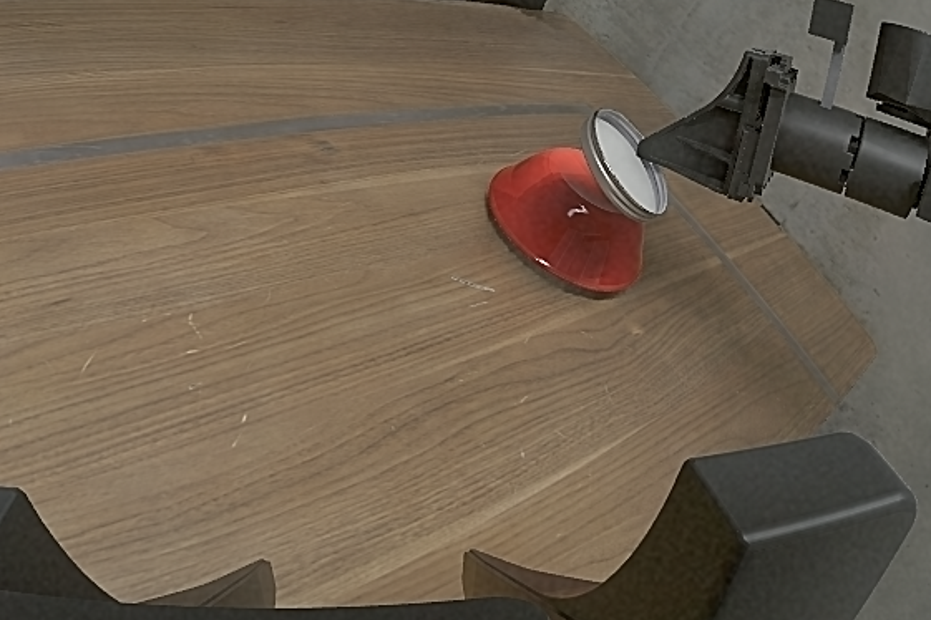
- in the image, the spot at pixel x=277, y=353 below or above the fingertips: above
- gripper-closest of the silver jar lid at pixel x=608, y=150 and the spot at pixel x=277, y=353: spot at pixel x=277, y=353
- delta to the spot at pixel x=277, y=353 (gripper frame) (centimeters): left by 5.0, down by 10.3, forward by 25.7
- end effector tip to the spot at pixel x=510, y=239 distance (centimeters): 44.4
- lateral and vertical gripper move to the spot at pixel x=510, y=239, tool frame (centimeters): right by 13.1, down by 9.5
